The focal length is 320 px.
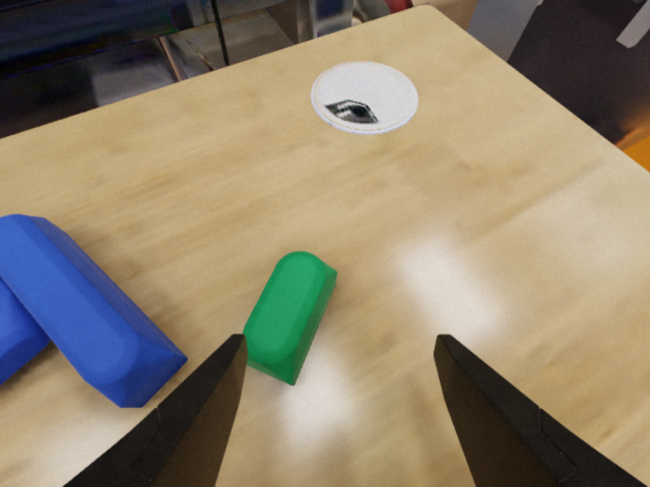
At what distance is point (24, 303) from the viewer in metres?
0.152

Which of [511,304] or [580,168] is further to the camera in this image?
[580,168]

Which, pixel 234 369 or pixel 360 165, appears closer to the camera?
pixel 234 369

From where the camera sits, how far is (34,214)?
219 mm

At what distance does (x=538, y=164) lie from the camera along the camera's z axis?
9.54 inches

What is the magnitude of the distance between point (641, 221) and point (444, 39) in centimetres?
23.6

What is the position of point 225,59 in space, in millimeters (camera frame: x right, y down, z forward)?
(-121, -226, 387)

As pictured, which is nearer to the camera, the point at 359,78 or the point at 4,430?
the point at 4,430

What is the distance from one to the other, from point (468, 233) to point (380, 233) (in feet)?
0.196

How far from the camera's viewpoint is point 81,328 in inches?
5.67

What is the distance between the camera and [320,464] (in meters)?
0.154

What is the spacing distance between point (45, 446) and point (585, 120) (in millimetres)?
1823

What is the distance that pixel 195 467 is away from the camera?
2.91 inches

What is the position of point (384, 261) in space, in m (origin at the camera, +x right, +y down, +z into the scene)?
(0.038, 0.011, 0.204)

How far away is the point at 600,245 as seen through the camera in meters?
0.211

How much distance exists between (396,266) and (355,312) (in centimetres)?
4.1

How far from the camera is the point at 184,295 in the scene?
19.3 cm

